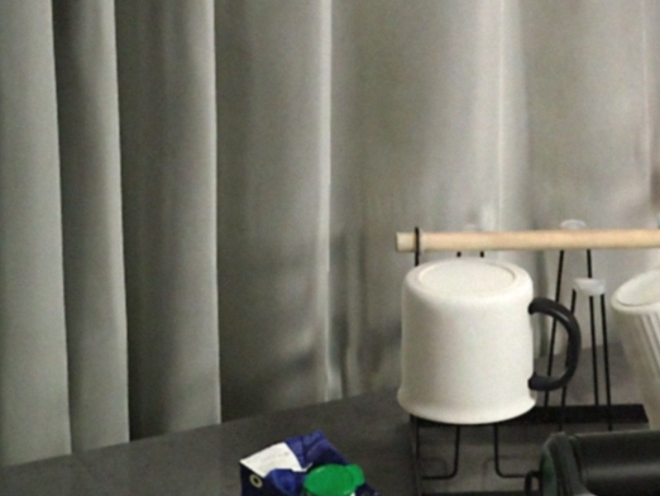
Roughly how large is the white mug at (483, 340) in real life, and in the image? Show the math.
True span ~ 12.0 cm
Opposite edges: (402, 337), (581, 345)
Span in the image = sqrt((581 - 402)**2 + (345 - 337)**2) = 179 px
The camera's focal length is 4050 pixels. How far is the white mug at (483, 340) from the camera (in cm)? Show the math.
Depth = focal length * true span / span in the image = 4050 * 12.0 / 179 = 271.5 cm
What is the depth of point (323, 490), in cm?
235.8
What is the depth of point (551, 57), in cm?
294.3
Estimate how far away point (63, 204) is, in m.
2.758
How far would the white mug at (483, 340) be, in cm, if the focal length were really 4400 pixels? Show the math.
Depth = focal length * true span / span in the image = 4400 * 12.0 / 179 = 295.0 cm
